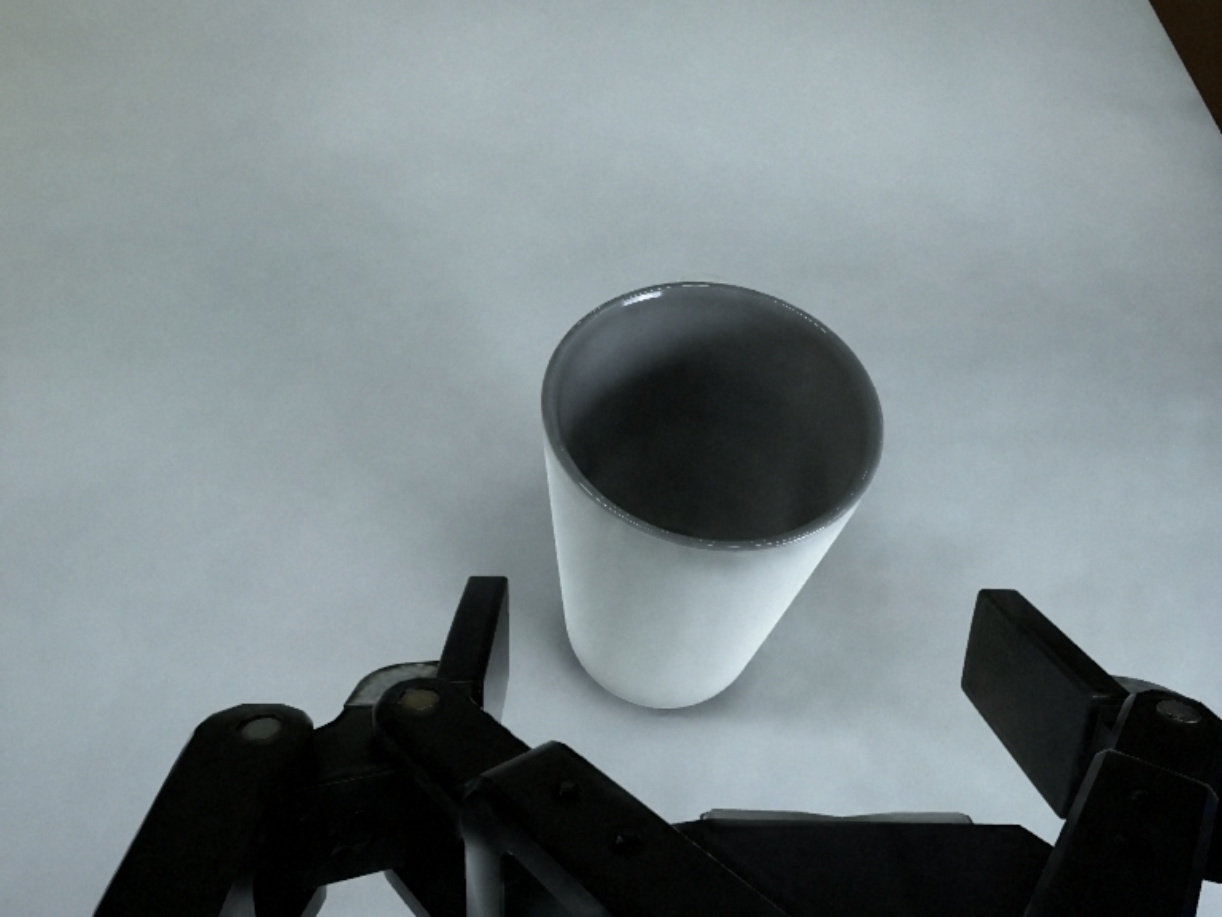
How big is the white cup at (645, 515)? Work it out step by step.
Real span ~ 12.1 cm
Endpoints: (566, 630), (792, 304)
Span in the image = sqrt((792 - 566)**2 + (630 - 304)**2) = 397 px
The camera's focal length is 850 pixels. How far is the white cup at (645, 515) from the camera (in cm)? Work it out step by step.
Distance = focal length * real span / span in the image = 850 * 12.1 / 397 = 25.9 cm
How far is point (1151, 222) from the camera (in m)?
0.47
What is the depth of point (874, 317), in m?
0.41
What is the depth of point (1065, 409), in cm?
38.4
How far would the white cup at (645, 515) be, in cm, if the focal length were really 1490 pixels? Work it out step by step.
Distance = focal length * real span / span in the image = 1490 * 12.1 / 397 = 45.4 cm
